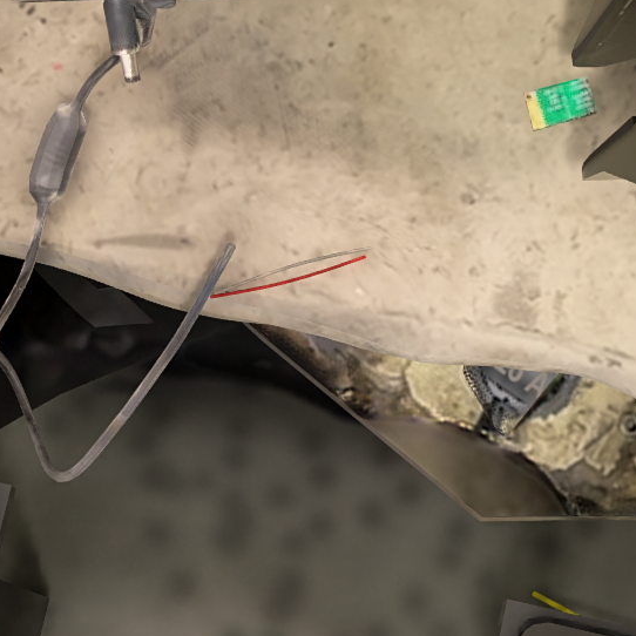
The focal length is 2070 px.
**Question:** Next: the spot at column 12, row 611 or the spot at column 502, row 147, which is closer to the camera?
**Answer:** Pretty sure it's the spot at column 502, row 147.

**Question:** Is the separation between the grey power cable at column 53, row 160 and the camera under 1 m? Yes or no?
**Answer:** yes

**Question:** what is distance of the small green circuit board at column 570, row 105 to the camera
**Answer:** Its depth is about 0.733 m.

